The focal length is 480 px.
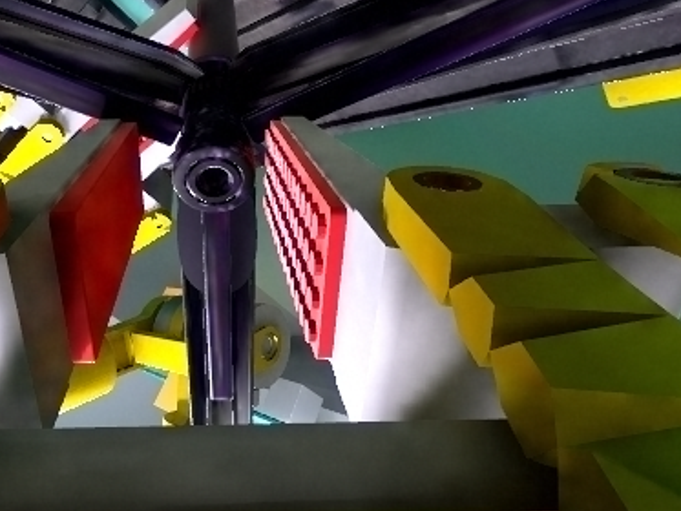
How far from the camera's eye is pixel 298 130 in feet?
0.295

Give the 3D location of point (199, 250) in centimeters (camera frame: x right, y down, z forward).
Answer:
(-4.4, -0.2, 13.7)

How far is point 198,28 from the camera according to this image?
13.9 cm

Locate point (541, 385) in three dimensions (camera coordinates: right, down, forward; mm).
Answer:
(8, 5, 24)

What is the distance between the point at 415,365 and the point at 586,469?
31mm

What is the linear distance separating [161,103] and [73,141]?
0.045m

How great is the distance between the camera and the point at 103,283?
0.062m

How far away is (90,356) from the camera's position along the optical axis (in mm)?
56

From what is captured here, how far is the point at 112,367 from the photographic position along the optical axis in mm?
390

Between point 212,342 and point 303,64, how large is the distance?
85 millimetres

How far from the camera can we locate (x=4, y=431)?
0.021 metres

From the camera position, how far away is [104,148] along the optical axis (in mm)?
74

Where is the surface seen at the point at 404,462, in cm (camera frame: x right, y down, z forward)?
(0.2, 1.0, 2.5)

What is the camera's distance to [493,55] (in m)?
0.106

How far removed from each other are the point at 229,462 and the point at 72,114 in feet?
0.531

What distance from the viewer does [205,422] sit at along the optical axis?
0.169 metres
